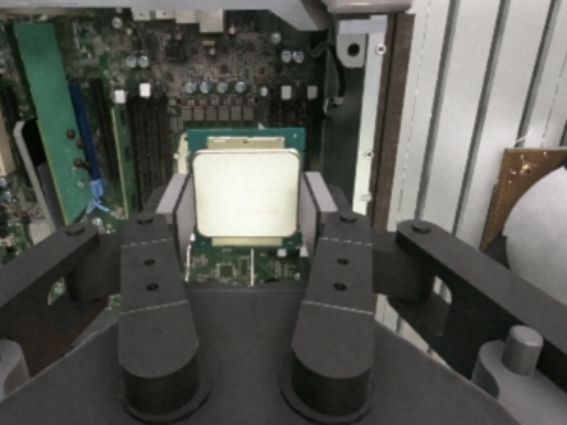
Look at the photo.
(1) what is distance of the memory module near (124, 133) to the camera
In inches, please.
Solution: Looks like 13 inches.
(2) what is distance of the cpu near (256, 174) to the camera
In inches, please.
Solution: Looks like 6 inches.
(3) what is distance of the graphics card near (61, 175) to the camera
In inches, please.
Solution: Looks like 12 inches.
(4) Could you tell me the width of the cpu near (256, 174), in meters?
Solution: Around 0.04 meters across.
